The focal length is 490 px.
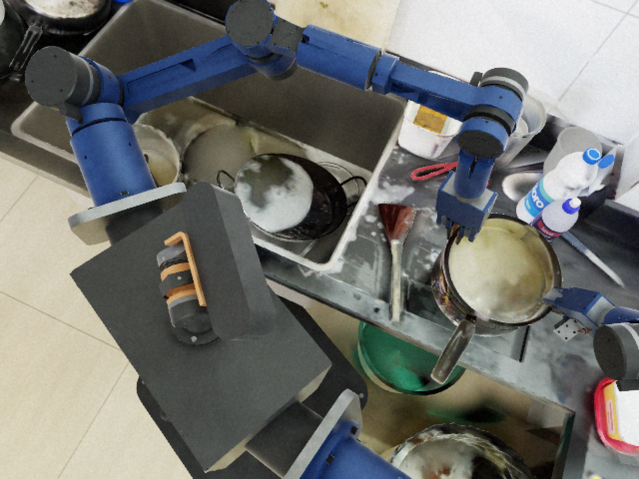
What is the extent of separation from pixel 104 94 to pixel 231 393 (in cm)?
48.3

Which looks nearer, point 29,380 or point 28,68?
point 28,68

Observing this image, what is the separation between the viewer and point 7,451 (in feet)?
5.340

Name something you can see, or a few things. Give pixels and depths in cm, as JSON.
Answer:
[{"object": "saucepan", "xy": [494, 271], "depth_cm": 95.2}, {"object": "wok", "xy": [274, 189], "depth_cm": 142.1}, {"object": "brown bristle brush", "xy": [388, 215], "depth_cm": 108.4}]

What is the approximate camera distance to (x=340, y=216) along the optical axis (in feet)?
4.649

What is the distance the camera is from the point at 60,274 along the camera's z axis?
1883 millimetres

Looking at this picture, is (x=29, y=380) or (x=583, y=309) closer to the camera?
(x=583, y=309)

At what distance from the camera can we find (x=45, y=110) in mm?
1178

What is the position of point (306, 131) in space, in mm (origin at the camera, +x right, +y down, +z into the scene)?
(-41, -332, 1507)

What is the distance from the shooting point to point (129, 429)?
5.528 feet

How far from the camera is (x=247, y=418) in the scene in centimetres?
55.1

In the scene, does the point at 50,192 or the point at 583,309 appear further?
the point at 50,192

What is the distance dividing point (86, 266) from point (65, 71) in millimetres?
285

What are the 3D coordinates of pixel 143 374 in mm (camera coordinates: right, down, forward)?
(-201, 154, 560)

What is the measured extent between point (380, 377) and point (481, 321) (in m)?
0.756

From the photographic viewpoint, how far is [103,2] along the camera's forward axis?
4.062 ft

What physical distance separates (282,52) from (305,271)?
1.518 feet

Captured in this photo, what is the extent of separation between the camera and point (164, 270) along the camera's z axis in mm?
476
